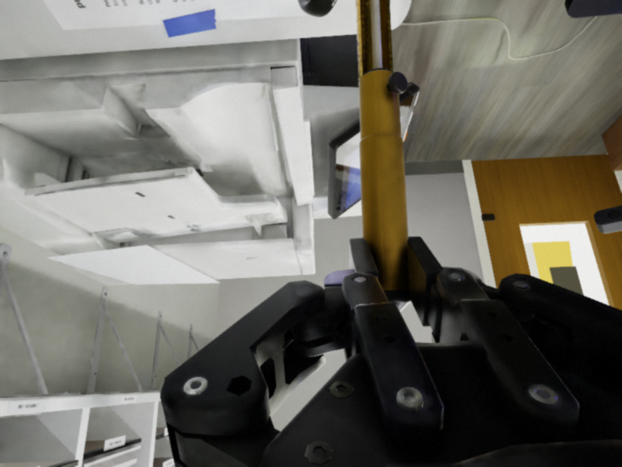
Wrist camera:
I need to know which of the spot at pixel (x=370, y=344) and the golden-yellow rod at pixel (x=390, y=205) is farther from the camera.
The golden-yellow rod at pixel (x=390, y=205), it's more distant.
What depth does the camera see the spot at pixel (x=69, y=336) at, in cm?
Its depth is about 101.1 cm.
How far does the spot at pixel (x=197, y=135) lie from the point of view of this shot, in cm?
I'd estimate 56.7 cm.
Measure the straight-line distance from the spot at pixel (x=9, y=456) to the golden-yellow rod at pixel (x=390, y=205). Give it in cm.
My estimate is 64.4 cm.
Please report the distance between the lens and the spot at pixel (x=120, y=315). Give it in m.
1.268 m from the camera.
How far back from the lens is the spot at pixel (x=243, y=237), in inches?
Looks like 30.4 in.
